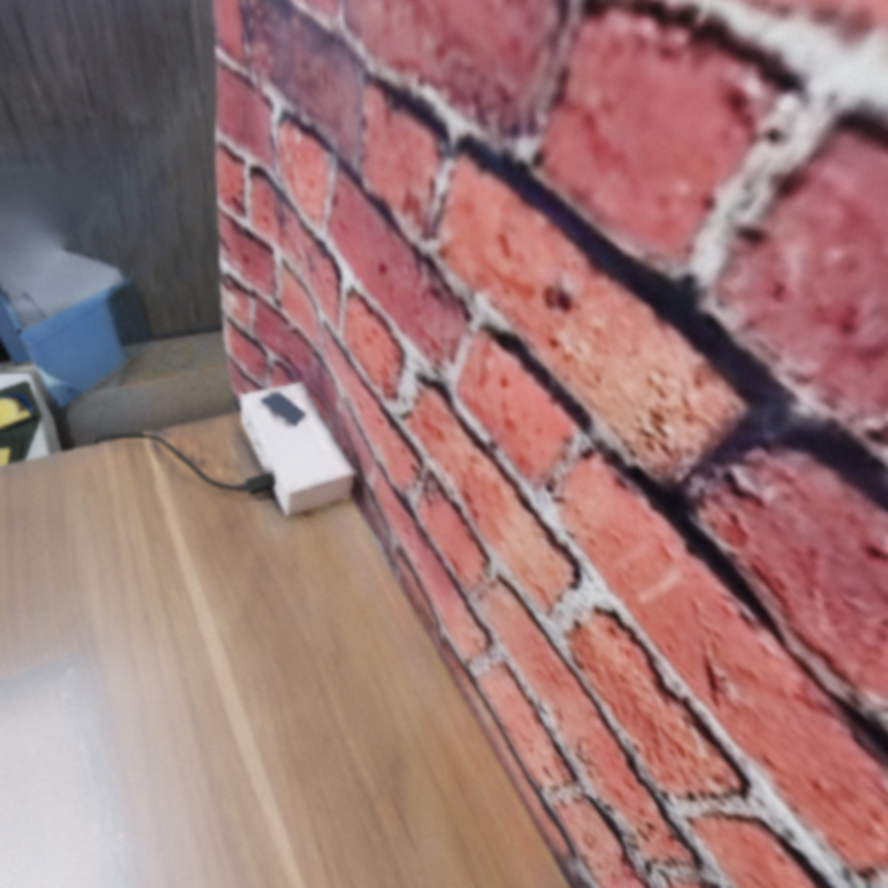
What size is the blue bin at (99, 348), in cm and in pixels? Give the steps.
Physical span ≈ 37.9 cm
Edge pixels: (38, 371), (143, 317)
Apparent span = √((143 - 38)² + (371 - 317)²) = 118 px
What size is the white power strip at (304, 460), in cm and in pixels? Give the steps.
Physical span ≈ 14.3 cm
Edge pixels: (269, 390), (326, 504)
Apparent span = √((326 - 269)² + (504 - 390)²) = 127 px
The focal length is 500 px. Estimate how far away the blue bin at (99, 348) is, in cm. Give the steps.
Distance from the camera = focal length · physical span / apparent span = 500 · 37.9 / 118 = 160.6 cm
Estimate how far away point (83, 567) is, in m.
0.44
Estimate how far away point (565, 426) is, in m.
0.26
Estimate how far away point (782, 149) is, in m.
0.15
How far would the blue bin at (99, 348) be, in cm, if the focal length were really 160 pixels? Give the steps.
Distance from the camera = focal length · physical span / apparent span = 160 · 37.9 / 118 = 51.4 cm
